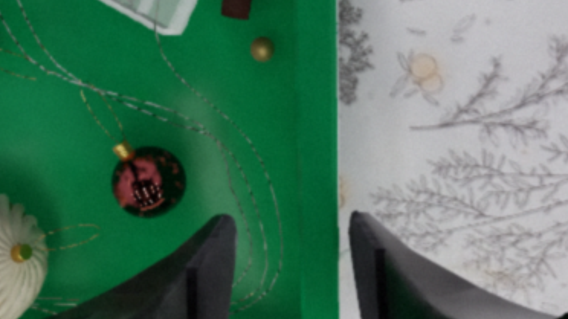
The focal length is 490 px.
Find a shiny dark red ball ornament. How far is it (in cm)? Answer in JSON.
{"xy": [150, 188], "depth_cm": 18.7}
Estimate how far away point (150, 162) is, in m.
0.190
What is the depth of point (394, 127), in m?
0.202
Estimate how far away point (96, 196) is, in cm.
22.2
